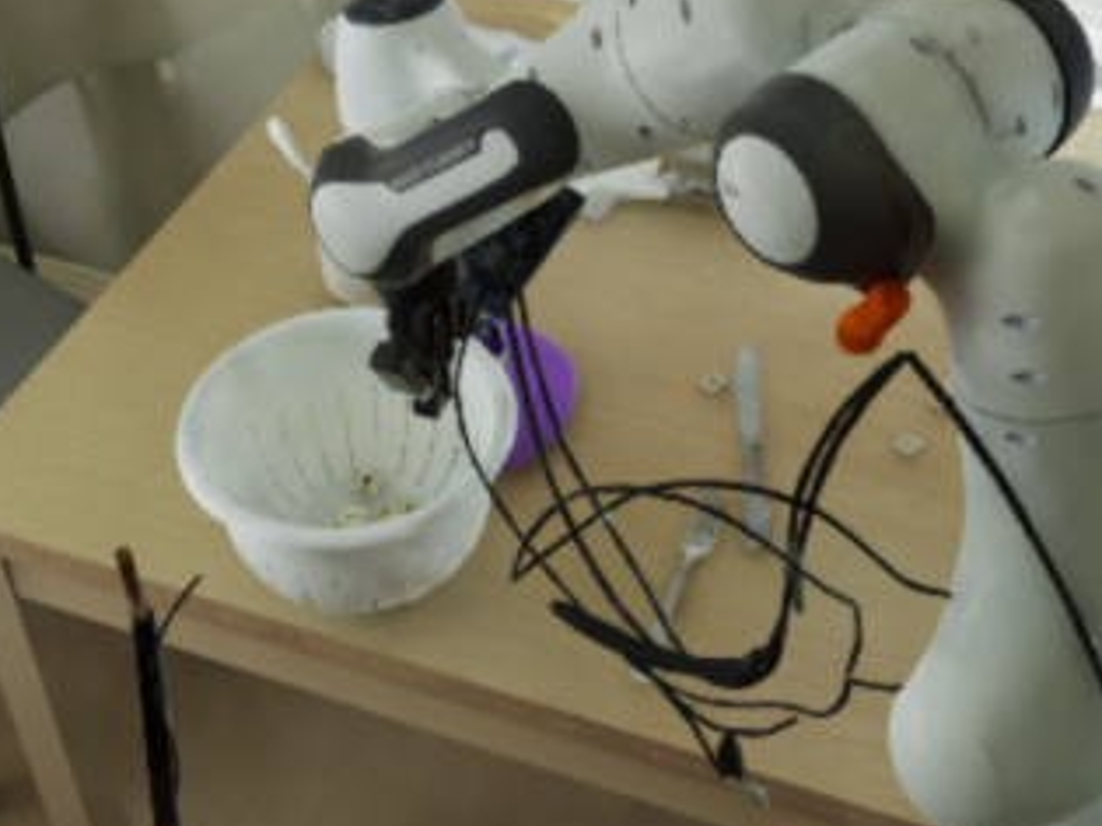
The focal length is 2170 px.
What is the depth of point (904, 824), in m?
1.582
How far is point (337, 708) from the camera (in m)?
2.638
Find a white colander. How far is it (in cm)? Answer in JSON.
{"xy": [264, 540], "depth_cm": 158.9}
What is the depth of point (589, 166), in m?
1.226
